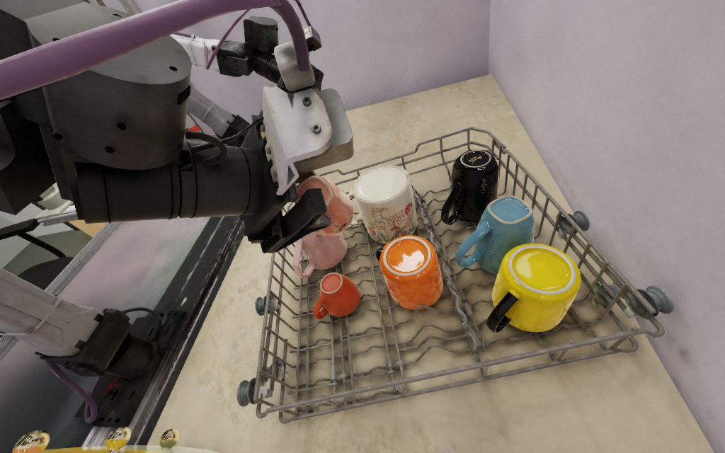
Question: Give me the direct distance from the blue cup @ (494, 233) to the small red orange cup @ (335, 301).
(A) 13.7 centimetres
(B) 25.4 centimetres
(C) 7.4 centimetres
Answer: B

Question: At what distance from the camera does point (106, 153) appear?
(A) 27.4 centimetres
(B) 13.9 centimetres
Answer: B

Question: How far do you reckon the grey dish rack @ (647, 300) is from the black cup @ (465, 198)?
(A) 6.8 centimetres
(B) 16.4 centimetres
(C) 25.5 centimetres
(D) 10.5 centimetres
Answer: C

Question: How far off is the blue cup @ (494, 233) from whoever took this picture?
(A) 17.6 centimetres
(B) 38.5 centimetres
(C) 84.1 centimetres
Answer: B

Question: how far away is point (143, 67) from the camera in this shot
(A) 12.4 centimetres
(B) 25.0 centimetres
(C) 50.3 centimetres
Answer: A

